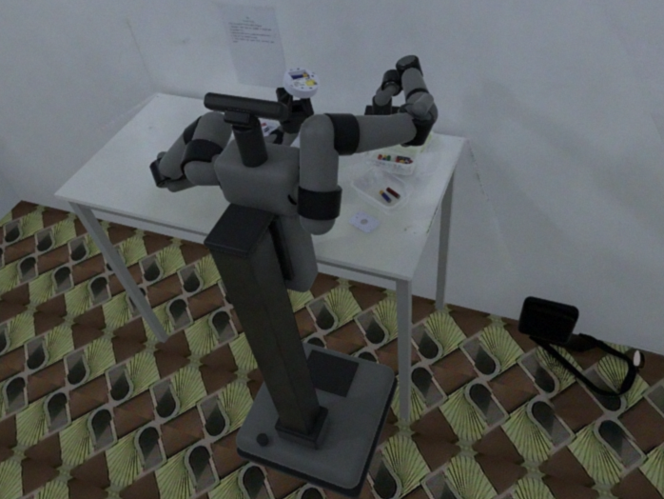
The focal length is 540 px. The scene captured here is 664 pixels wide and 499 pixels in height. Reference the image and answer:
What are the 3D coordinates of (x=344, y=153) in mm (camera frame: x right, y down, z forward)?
(27, -200, 1136)

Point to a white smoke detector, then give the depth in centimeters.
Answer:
(296, 85), 144.0 centimeters

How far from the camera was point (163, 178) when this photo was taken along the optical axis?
57.85 inches

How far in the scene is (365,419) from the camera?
6.338 ft

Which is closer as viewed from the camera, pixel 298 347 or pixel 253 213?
pixel 253 213

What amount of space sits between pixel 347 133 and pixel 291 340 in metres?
0.631

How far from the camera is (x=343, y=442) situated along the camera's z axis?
6.186ft

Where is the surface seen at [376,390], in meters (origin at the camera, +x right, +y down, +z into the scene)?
(0.164, 0.523, 2.001)

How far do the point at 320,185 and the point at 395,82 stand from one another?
1.701ft

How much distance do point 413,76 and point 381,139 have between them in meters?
0.325

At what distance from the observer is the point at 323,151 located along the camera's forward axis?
43.16 inches

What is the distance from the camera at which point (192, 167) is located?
1231 mm

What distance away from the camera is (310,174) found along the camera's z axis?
111.9cm

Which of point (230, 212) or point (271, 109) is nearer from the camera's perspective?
point (271, 109)

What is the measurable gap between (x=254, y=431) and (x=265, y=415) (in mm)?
70

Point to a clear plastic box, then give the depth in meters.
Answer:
(367, 189), 1.659 meters

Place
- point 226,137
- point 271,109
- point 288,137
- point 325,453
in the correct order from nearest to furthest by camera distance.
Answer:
point 271,109, point 226,137, point 288,137, point 325,453

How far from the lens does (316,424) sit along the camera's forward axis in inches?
72.87

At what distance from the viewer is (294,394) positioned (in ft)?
5.289
